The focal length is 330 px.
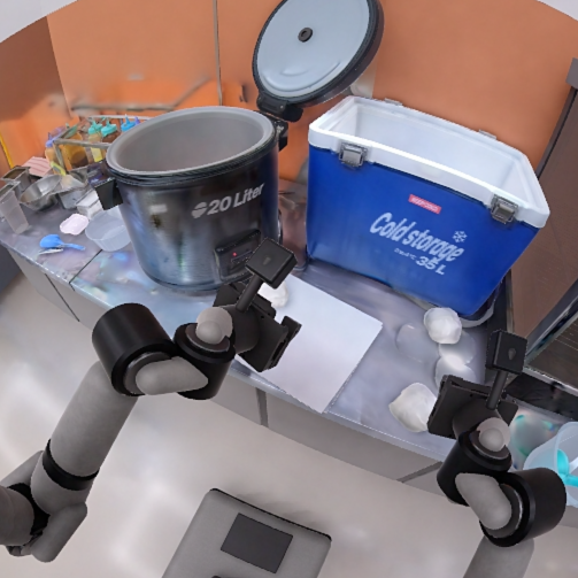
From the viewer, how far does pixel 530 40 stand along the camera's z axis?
446mm

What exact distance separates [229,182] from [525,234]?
56.2 cm

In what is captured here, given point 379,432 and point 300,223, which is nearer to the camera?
point 379,432

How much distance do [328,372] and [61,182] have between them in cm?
111.0

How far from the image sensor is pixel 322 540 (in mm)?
837

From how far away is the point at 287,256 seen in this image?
0.34 m

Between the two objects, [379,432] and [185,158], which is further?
[185,158]

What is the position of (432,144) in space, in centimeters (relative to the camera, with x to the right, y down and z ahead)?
(37.0, -38.0, 73.3)

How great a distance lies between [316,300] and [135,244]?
432 millimetres

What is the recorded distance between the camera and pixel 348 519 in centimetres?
102.2

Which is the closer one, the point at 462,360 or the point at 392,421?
the point at 392,421

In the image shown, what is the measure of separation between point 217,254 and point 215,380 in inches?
16.13

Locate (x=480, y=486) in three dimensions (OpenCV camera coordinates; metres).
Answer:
(0.151, 0.151, 0.189)

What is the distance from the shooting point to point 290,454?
3.932 ft

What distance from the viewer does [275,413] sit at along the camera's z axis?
0.94 metres

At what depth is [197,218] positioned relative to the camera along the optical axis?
0.57 m

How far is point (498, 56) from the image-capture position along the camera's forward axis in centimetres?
51.9
